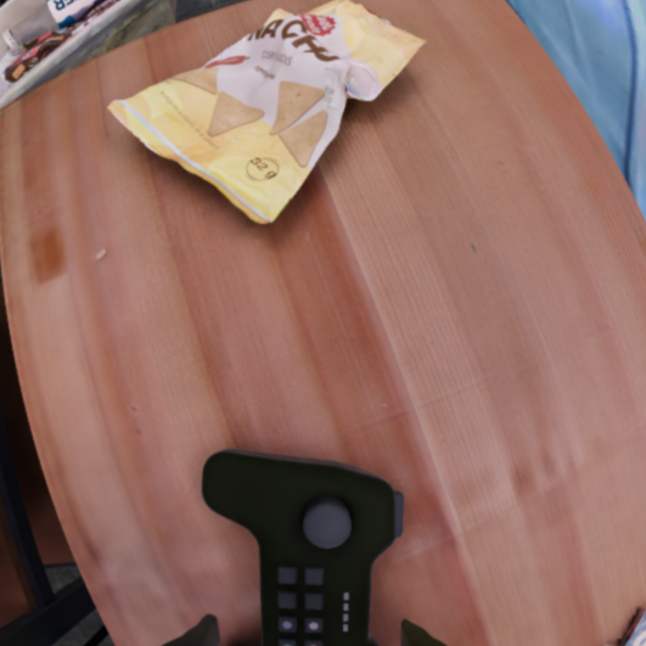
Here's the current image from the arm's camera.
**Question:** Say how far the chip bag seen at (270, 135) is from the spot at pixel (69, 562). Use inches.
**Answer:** approx 25.9 in

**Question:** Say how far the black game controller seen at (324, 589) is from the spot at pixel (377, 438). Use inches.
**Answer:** approx 3.4 in

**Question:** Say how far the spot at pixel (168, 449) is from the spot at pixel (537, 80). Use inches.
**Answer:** approx 14.4 in

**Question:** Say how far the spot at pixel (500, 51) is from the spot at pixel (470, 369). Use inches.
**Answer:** approx 9.8 in

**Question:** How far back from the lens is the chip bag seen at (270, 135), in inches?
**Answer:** Its depth is about 9.9 in.

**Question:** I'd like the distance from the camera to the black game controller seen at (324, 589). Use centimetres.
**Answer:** 19.0 cm.

